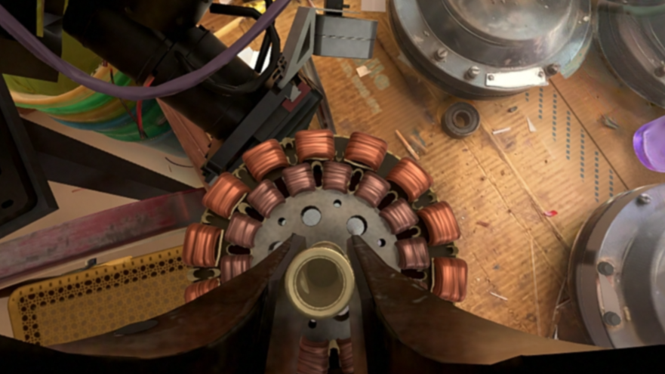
sideways offset of the ball bearing seen at (446,122) from fingertips: Right 115 mm.
depth reading for the ball bearing seen at (446,122): 319 mm.
